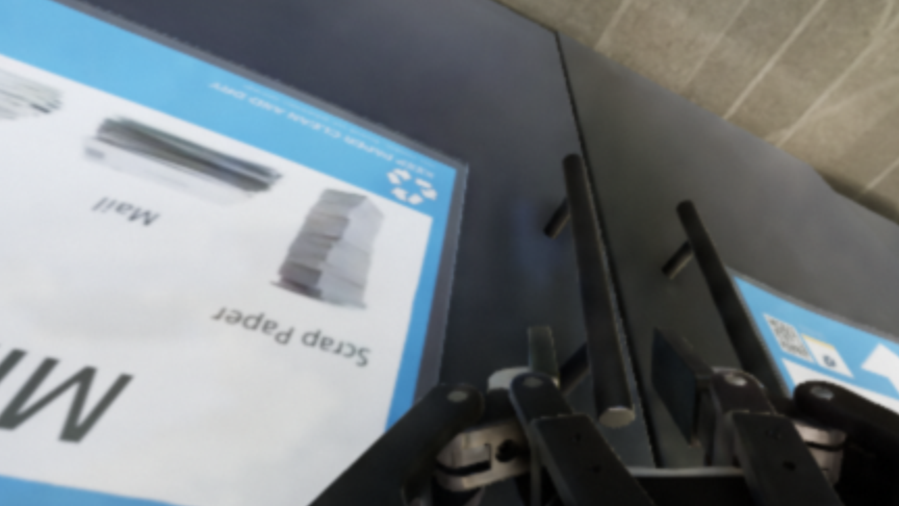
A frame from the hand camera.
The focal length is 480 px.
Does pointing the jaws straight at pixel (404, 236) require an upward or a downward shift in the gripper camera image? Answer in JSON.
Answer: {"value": "up"}
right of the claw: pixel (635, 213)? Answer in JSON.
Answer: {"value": true}
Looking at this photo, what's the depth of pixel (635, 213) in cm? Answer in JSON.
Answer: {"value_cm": 33.1}
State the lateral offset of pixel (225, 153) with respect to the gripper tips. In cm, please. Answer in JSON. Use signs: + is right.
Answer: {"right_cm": -14.2}
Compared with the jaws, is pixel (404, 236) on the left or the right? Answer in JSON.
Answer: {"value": "left"}
